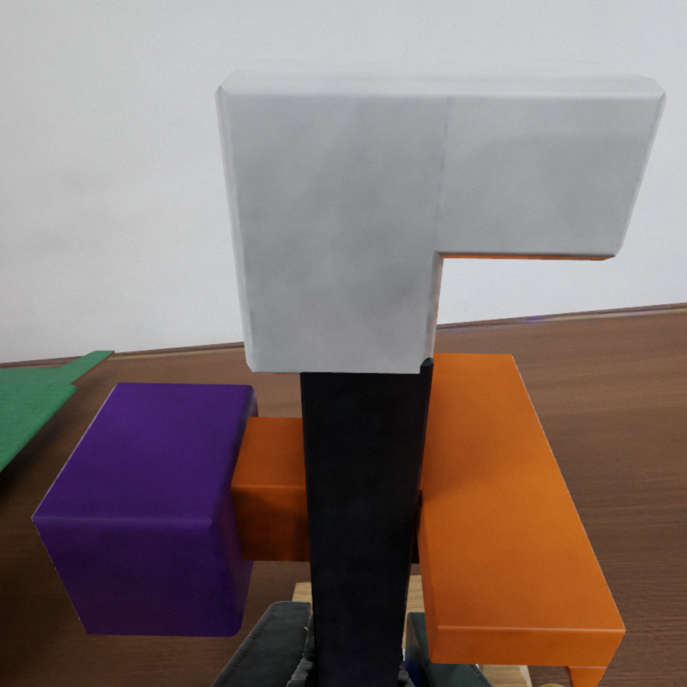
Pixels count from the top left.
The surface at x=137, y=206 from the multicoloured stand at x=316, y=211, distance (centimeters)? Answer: ~49.4 cm
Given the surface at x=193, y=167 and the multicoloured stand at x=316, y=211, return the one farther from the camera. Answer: The surface at x=193, y=167
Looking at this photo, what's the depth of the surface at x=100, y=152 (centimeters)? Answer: ~45.9 cm
